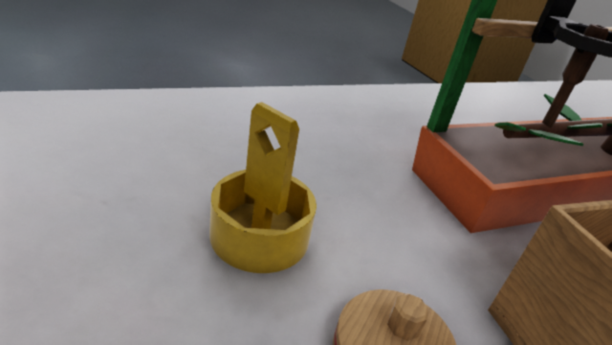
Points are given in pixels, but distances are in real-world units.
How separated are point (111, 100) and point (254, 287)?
0.843ft

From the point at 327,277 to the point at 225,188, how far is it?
0.087m

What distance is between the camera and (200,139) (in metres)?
0.376

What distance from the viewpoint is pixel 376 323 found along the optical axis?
0.713ft

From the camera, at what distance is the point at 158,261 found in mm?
258

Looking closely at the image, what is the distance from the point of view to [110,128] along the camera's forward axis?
0.367 m

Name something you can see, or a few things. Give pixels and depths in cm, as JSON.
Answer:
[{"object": "orange planter box", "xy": [491, 191], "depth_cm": 29.9}, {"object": "yellow octagonal container", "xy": [260, 197], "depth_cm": 26.6}]

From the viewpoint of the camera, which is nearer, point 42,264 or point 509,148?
point 42,264

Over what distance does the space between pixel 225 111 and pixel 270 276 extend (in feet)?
0.695

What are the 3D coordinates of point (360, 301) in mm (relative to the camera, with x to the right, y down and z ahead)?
(30, 70, 234)

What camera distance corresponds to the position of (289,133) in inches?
9.05

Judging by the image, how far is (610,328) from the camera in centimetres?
19.3

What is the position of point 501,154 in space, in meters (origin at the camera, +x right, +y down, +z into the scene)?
(0.156, -0.014, 0.343)

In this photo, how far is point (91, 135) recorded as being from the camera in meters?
0.354

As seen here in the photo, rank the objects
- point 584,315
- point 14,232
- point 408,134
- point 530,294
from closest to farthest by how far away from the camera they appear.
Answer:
point 584,315 < point 530,294 < point 14,232 < point 408,134

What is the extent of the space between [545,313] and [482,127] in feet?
0.635

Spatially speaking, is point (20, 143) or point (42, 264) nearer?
point (42, 264)

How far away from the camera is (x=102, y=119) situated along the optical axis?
378 millimetres
